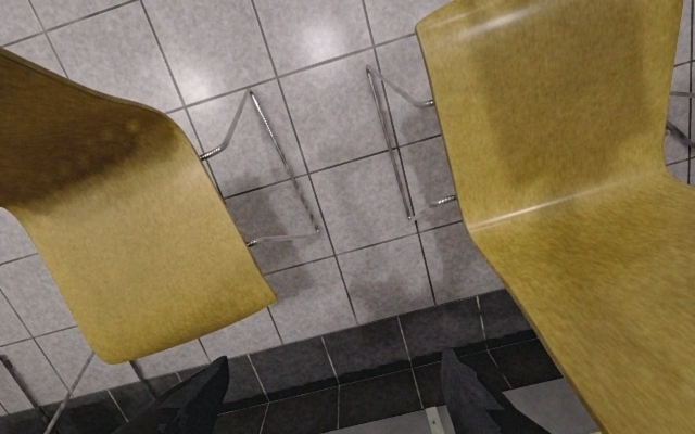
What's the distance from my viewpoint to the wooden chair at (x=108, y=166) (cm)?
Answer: 55.3 cm
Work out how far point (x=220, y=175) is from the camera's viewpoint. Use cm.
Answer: 99.2 cm
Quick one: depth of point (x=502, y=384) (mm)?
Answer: 1030 mm
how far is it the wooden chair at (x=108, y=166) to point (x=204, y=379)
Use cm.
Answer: 61.3 cm
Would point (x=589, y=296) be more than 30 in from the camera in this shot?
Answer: no
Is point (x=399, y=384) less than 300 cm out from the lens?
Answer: yes
